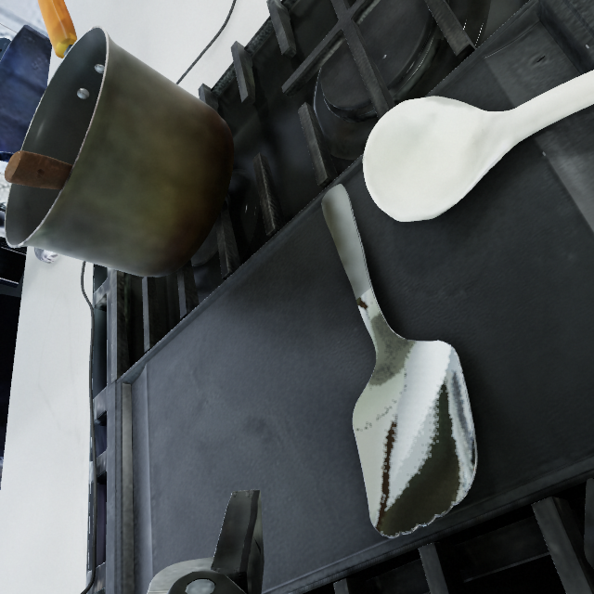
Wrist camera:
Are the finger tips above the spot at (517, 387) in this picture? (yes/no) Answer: No
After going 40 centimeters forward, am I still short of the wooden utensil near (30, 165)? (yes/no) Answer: No
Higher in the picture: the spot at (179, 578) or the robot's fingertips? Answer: The robot's fingertips
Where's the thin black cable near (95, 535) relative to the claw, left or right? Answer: left
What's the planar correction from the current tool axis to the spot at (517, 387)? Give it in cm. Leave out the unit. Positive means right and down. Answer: (6.8, -0.1)
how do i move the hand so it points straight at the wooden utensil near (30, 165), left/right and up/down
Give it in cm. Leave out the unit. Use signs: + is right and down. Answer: (-19.8, -11.0)
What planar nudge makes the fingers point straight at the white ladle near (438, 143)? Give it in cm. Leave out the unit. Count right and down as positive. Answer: (5.0, -11.9)
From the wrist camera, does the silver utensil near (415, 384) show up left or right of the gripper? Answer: right
